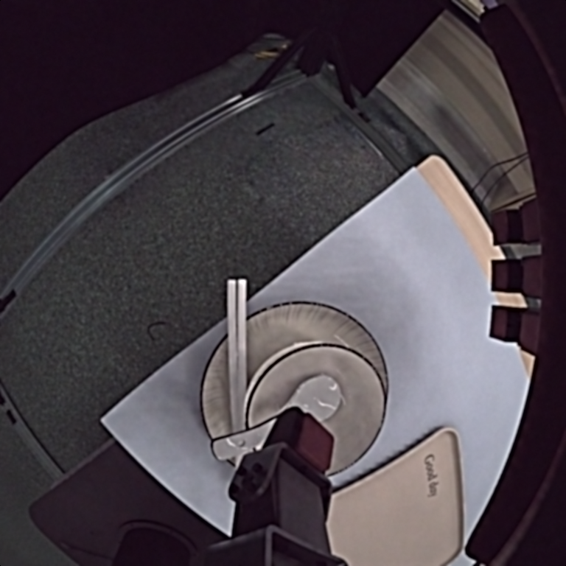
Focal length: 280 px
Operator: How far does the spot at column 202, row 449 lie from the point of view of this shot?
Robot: 0.239 metres
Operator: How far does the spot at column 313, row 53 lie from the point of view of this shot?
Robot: 0.903 metres
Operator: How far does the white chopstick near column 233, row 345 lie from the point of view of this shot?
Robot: 0.219 metres
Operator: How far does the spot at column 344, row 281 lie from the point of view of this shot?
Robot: 0.288 metres
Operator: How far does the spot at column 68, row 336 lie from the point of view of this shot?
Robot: 0.765 metres
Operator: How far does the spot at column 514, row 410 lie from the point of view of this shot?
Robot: 0.326 metres
